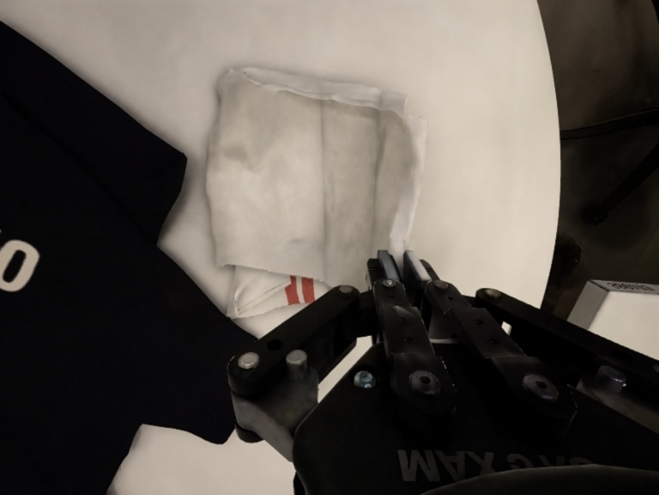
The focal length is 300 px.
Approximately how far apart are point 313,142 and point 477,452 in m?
0.196

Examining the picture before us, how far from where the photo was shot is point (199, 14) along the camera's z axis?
185 millimetres

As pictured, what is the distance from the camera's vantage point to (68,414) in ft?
0.941

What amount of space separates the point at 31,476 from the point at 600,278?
1.660 m

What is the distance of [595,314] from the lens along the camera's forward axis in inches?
11.99

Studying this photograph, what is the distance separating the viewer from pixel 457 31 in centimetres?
19.8

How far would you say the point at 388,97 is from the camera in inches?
6.79

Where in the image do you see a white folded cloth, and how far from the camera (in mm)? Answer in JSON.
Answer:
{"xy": [318, 227], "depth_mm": 236}

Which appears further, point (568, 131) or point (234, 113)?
point (568, 131)

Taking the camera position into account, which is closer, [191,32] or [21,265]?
[191,32]

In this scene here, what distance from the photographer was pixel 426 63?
0.204 m

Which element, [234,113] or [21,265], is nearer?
[234,113]

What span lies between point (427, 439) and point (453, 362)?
0.090 feet

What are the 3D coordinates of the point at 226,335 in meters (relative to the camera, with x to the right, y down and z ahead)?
(-0.092, 0.079, 0.264)

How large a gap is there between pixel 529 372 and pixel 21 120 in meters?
0.298

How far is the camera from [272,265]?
24.2cm

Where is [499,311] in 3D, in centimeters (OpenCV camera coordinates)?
(6.2, 2.3, 10.8)

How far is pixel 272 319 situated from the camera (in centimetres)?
27.5

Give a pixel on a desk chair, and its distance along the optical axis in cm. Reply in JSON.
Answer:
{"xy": [627, 183], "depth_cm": 92.0}
